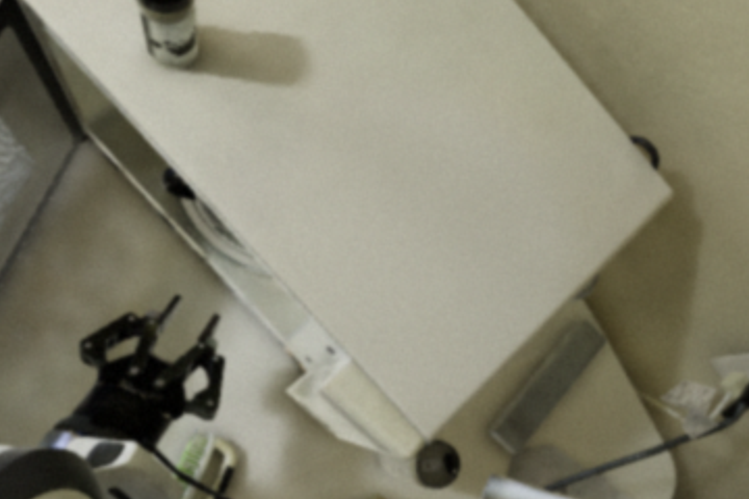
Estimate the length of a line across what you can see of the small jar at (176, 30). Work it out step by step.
Real size ≈ 4.1 cm
Endpoints: (141, 33), (197, 29)
Apparent size = sqrt((197 - 141)^2 + (33 - 29)^2) = 56 px
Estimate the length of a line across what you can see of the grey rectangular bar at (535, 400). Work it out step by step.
Real size ≈ 22.1 cm
Endpoints: (501, 444), (594, 327)
Apparent size = sqrt((594 - 501)^2 + (444 - 327)^2) = 149 px
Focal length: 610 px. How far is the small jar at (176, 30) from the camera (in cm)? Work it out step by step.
Distance from the camera = focal length * real size / apparent size = 610 * 4.1 / 56 = 44.7 cm
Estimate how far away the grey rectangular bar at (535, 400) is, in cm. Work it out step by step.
Distance from the camera = focal length * real size / apparent size = 610 * 22.1 / 149 = 90.5 cm
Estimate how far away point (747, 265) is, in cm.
66.8
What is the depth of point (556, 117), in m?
0.581
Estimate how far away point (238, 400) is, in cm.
79.2
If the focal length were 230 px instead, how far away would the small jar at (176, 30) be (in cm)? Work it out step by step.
Distance from the camera = focal length * real size / apparent size = 230 * 4.1 / 56 = 16.8 cm
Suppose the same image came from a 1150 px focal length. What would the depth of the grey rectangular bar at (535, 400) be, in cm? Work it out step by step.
Distance from the camera = focal length * real size / apparent size = 1150 * 22.1 / 149 = 170.6 cm
